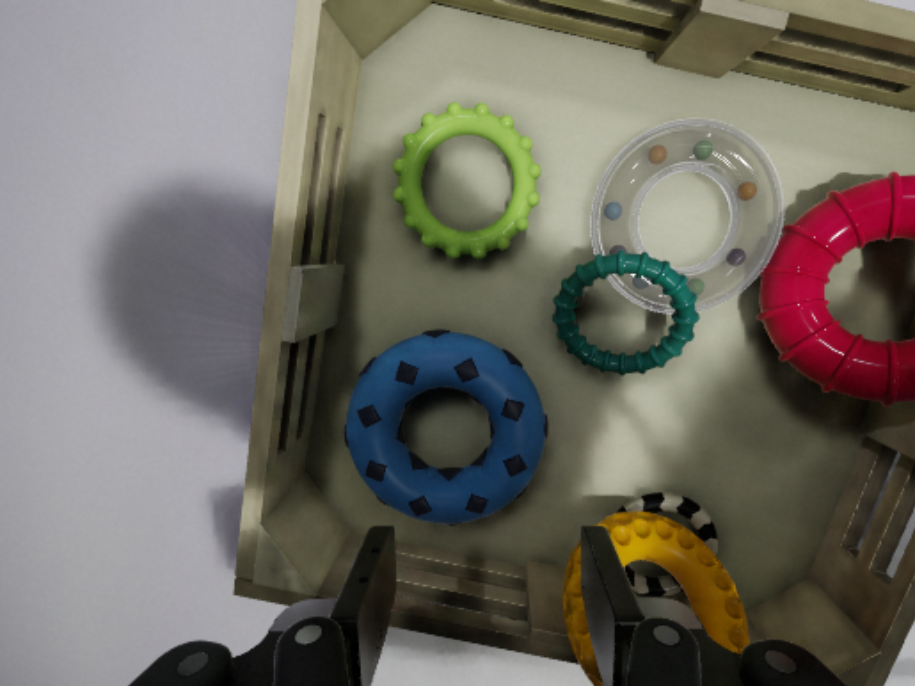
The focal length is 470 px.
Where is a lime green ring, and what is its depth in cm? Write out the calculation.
Location: (500, 134)
Edges: (461, 254), (471, 108)
Span in the image = √((471 − 461)² + (254 − 108)²) = 146 px
True span ≈ 6.1 cm
Distance = focal length × true span ÷ span in the image = 470 × 6.1 ÷ 146 = 19.6 cm
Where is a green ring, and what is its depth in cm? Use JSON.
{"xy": [569, 336], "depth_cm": 22.1}
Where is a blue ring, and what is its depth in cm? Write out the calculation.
Location: (398, 379)
Edges: (402, 341), (489, 515)
Span in the image = √((489 − 402)² + (515 − 341)²) = 195 px
True span ≈ 9.3 cm
Distance = focal length × true span ÷ span in the image = 470 × 9.3 ÷ 195 = 22.4 cm
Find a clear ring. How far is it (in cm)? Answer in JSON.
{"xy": [658, 150], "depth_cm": 19.4}
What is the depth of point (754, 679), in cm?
8.1
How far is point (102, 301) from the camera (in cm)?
24.1
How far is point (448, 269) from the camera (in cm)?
22.9
